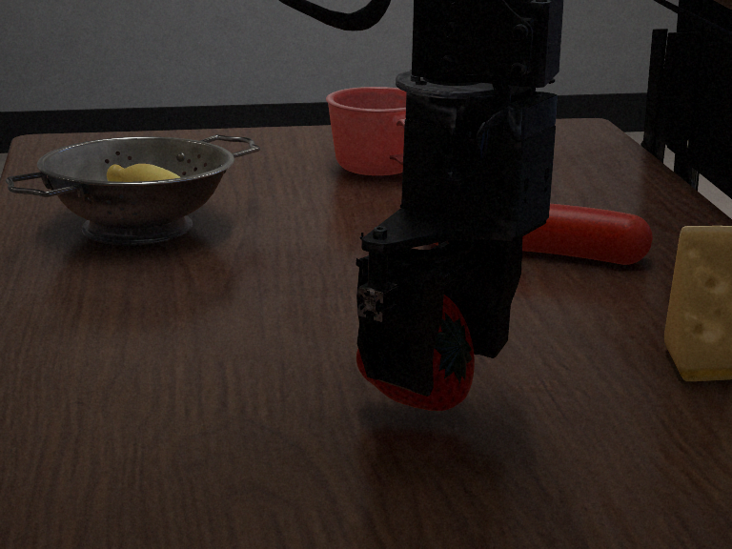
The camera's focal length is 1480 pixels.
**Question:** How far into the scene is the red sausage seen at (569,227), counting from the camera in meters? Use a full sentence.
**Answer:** The distance from the camera to the red sausage seen at (569,227) comes out to 0.726 metres.

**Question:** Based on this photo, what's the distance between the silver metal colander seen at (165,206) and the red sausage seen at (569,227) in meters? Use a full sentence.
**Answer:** The red sausage seen at (569,227) lies at a distance from the silver metal colander seen at (165,206) of about 0.200 metres.

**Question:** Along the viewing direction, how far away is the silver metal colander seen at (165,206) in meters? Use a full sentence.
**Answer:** Measured from the camera, the silver metal colander seen at (165,206) is 0.734 metres away.

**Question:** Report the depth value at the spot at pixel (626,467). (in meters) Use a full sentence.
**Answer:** The distance from the camera to the spot at pixel (626,467) is 0.526 metres.

